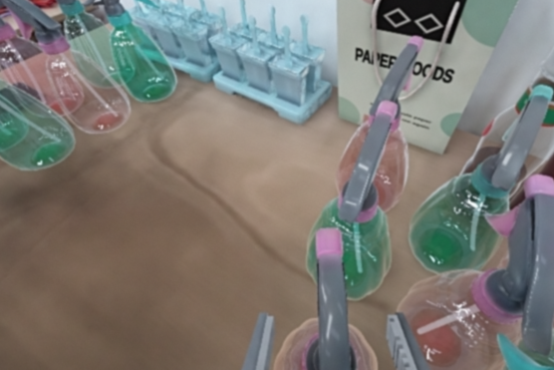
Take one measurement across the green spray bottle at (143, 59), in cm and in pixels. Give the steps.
Physical span ≈ 8.0 cm
Endpoints: (118, 74), (161, 49)
Span in pixels = √((161 - 118)² + (74 - 49)²) = 50 px
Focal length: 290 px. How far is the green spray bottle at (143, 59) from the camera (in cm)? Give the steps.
Depth = focal length × physical span / span in pixels = 290 × 8.0 / 50 = 46.4 cm
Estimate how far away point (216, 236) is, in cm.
36.3
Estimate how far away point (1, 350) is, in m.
0.286
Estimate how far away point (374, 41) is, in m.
0.347
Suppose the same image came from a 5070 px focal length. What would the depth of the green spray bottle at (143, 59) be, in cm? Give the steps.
Depth = focal length × physical span / span in pixels = 5070 × 8.0 / 50 = 811.2 cm
